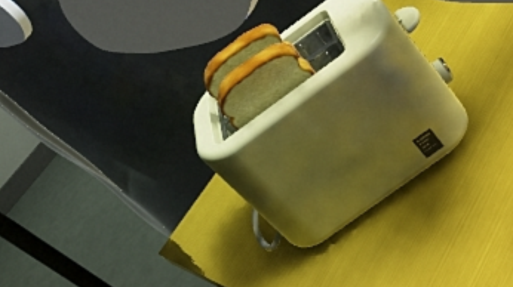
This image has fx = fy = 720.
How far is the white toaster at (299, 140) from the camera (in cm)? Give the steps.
Physical size ≈ 21.7 cm
Edges: (234, 189), (420, 51)
Apparent size = √((420 - 234)² + (189 - 51)²) = 232 px
Distance = focal length · physical size / apparent size = 720 · 21.7 / 232 = 67.3 cm
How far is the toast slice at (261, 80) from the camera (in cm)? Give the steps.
Physical size ≈ 8.3 cm
Edges: (221, 111), (296, 55)
Apparent size = √((296 - 221)² + (111 - 55)²) = 94 px
Distance = focal length · physical size / apparent size = 720 · 8.3 / 94 = 63.6 cm
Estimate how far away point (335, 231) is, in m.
0.720
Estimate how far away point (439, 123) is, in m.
0.689
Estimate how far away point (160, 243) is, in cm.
227.3
